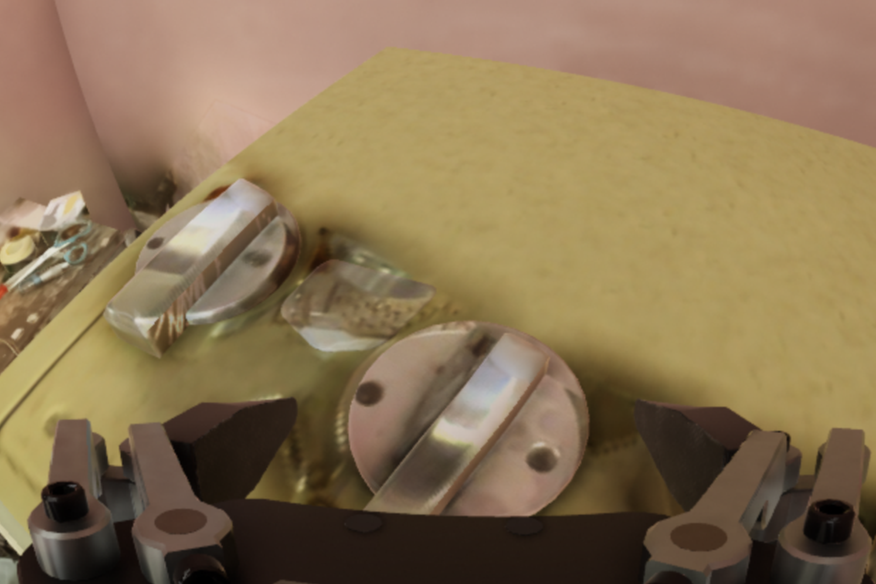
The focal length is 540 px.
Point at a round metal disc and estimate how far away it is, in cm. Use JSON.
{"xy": [461, 448], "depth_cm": 14.5}
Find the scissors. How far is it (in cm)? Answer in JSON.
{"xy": [14, 278], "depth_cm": 77.0}
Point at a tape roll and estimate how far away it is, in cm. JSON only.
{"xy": [7, 255], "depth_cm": 78.4}
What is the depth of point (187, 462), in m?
0.08
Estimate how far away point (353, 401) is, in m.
0.17
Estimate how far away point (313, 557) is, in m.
0.05
